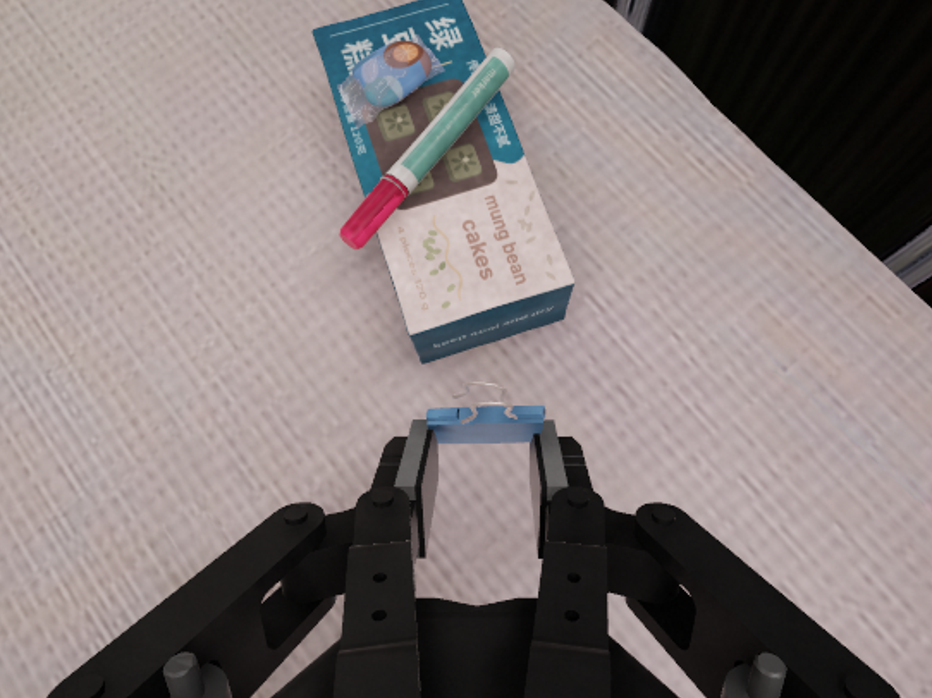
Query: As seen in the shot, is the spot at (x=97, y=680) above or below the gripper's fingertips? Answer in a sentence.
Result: In the shot, the spot at (x=97, y=680) is below the gripper's fingertips.
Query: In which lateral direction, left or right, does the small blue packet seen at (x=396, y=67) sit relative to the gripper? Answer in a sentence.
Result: For alignment with the small blue packet, the direction of travel is left.
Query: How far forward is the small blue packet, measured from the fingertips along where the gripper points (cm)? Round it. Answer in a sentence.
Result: The approach depth from the fingertips to the small blue packet is about 24 centimeters.
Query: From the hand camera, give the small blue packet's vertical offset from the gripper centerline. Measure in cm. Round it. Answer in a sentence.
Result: To bring the jaws onto the small blue packet vertically in the wrist view, the gripper should travel 11 centimeters up.
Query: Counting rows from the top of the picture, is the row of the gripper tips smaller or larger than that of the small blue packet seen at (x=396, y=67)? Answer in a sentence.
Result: The row number is larger for the gripper tips.
